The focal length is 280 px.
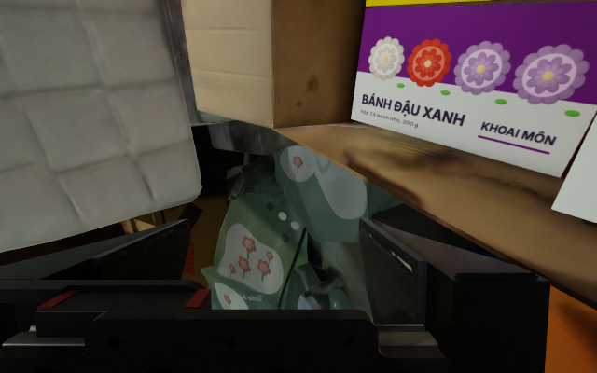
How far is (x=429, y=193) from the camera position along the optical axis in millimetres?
248

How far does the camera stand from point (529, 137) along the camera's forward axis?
25.7 cm

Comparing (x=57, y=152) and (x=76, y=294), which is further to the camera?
(x=57, y=152)

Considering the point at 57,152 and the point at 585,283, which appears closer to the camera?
the point at 585,283

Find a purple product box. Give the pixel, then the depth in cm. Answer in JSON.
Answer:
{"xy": [528, 80], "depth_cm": 24.5}

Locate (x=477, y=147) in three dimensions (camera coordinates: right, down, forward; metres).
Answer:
(0.185, -0.040, 0.290)

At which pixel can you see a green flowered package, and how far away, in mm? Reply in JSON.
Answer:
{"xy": [272, 239], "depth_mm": 732}

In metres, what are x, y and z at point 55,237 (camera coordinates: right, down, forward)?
(-0.349, 0.073, 0.402)

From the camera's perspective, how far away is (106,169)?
1.362 ft

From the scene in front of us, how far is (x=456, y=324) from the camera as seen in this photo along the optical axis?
0.065 m

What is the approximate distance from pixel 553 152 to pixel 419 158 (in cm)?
11.0

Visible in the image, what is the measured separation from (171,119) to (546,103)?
0.469 meters

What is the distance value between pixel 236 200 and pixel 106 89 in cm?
43.3

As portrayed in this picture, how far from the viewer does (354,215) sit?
0.523 meters

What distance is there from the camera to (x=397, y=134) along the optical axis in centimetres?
34.2

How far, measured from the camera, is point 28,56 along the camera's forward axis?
355mm

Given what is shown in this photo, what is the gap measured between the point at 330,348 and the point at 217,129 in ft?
2.673

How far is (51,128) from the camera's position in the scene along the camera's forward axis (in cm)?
37.7

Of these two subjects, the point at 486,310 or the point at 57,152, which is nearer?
the point at 486,310
